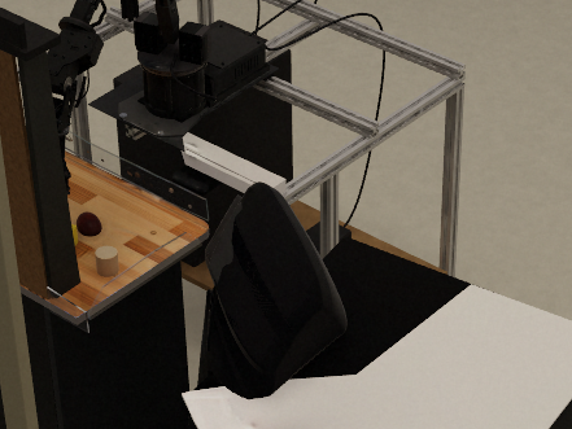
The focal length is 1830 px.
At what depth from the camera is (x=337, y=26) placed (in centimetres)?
287.8

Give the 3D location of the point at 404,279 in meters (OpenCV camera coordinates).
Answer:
(0.157, 0.086, 2.423)

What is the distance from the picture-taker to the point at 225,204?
296.8 cm

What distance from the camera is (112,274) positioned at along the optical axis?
7.711 ft

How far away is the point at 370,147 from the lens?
2.630 metres

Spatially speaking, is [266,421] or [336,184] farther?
[336,184]

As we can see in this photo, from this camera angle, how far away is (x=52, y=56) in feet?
7.502

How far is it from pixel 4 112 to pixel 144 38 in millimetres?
443

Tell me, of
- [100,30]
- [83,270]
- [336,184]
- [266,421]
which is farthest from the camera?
[100,30]

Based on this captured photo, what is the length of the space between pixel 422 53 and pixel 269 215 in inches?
24.46

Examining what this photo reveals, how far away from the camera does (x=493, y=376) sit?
7.388ft

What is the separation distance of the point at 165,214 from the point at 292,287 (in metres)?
0.314

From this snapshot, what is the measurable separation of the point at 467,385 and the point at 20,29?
69.0cm

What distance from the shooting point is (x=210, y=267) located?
88.19 inches

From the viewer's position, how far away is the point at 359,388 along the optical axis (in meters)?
2.238

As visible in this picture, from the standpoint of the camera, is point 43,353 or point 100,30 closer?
point 43,353

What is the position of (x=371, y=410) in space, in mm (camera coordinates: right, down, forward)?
(103, 237, 2205)

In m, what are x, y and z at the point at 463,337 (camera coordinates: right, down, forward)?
(0.226, 0.156, 2.315)

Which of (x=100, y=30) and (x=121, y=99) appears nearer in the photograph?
(x=121, y=99)

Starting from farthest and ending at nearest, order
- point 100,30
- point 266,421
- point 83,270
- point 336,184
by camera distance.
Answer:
point 100,30
point 336,184
point 83,270
point 266,421

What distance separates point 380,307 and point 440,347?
0.114m

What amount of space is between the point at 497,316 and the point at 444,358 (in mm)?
111

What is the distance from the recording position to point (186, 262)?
297.8 centimetres
